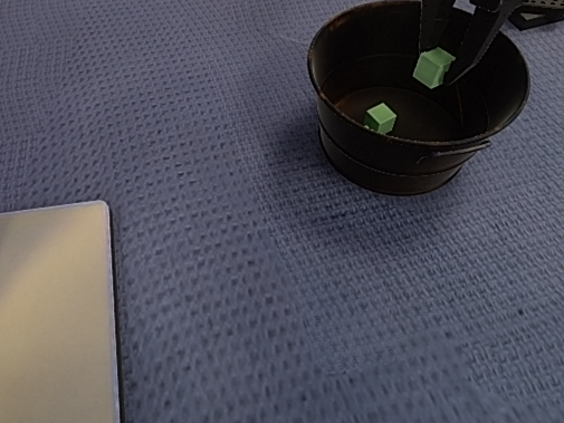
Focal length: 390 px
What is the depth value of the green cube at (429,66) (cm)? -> 29.1 cm
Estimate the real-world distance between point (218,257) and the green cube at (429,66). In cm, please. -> 22.2 cm
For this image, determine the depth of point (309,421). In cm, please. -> 25.5 cm
